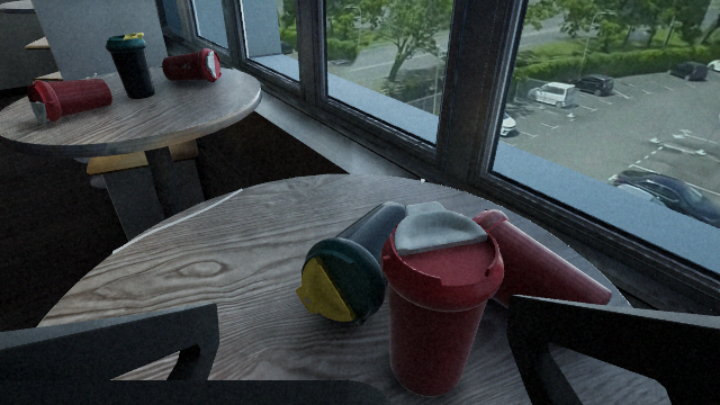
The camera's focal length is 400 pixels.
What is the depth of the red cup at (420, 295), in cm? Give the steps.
True size ≈ 7.4 cm
Opposite edges: (388, 281), (480, 321)
Apparent size = √((480 - 388)² + (321 - 281)²) = 100 px
Depth = focal length · true size / apparent size = 400 · 7.4 / 100 = 29.6 cm
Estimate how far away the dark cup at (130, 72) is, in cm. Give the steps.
True size ≈ 15.3 cm
Opposite edges: (123, 34), (135, 98)
Apparent size = √((135 - 123)² + (98 - 34)²) = 65 px
Depth = focal length · true size / apparent size = 400 · 15.3 / 65 = 94.2 cm
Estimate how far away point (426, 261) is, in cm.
27.3
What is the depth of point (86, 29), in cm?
150.3
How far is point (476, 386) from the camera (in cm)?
34.0
